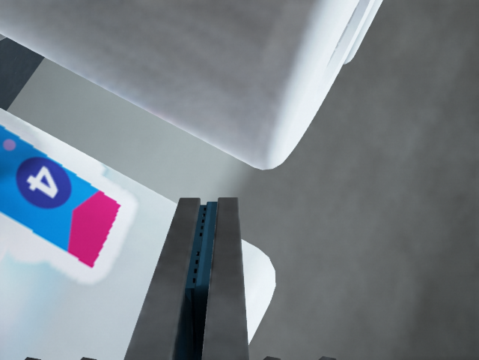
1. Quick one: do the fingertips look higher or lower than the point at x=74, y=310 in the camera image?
higher
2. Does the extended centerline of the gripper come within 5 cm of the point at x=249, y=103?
yes
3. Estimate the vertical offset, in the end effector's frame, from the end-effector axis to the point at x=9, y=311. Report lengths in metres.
0.067 m down
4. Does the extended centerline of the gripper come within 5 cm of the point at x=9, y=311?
no
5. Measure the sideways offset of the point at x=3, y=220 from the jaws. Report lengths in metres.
0.102 m left
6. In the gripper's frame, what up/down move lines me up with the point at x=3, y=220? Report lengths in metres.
0.036 m down
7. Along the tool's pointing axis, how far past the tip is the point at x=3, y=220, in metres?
roughly 0.090 m
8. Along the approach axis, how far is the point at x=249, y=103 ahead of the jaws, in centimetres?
roughly 1.5 cm
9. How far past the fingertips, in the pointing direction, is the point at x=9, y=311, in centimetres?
roughly 6.2 cm
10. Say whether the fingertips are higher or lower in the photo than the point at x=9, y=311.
higher
